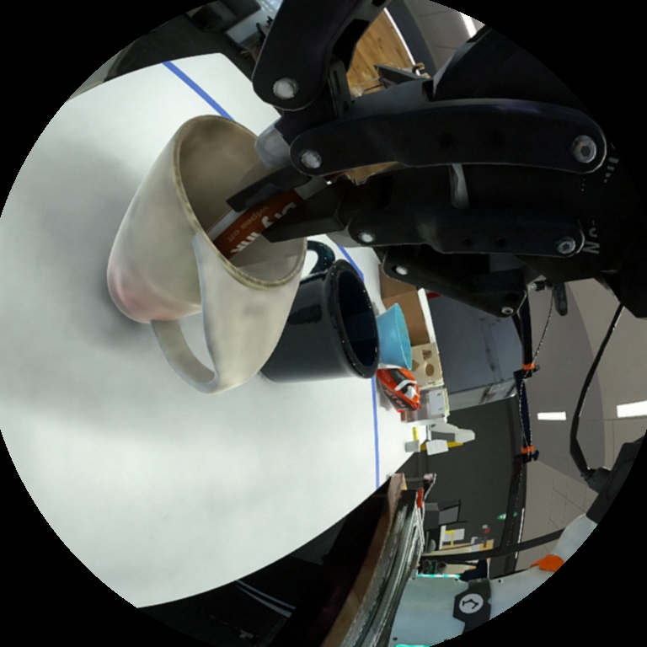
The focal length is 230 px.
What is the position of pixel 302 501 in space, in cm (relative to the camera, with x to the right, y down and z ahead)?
(-2.3, 19.0, 20.0)

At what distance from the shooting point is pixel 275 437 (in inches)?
7.85

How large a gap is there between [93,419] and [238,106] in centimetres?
44.5

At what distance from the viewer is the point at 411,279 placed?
0.263 feet

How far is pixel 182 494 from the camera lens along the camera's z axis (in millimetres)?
104

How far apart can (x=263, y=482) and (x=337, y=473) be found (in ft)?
0.472

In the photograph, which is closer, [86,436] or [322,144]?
[322,144]

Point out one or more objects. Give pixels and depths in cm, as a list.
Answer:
- beige cup (259, 294): 8.2 cm
- red snack bag (398, 382): 50.2 cm

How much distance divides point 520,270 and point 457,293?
0.027 m

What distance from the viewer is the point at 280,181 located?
5.8 centimetres

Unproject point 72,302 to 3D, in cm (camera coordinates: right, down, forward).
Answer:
(-13.9, -1.1, 7.5)

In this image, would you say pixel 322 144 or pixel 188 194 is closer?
pixel 322 144

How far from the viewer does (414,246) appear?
0.074m

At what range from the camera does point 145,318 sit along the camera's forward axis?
0.101m

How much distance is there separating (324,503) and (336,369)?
197mm

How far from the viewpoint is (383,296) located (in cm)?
74.4

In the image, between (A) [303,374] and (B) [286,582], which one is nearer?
(A) [303,374]

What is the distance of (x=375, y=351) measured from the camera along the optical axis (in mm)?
218
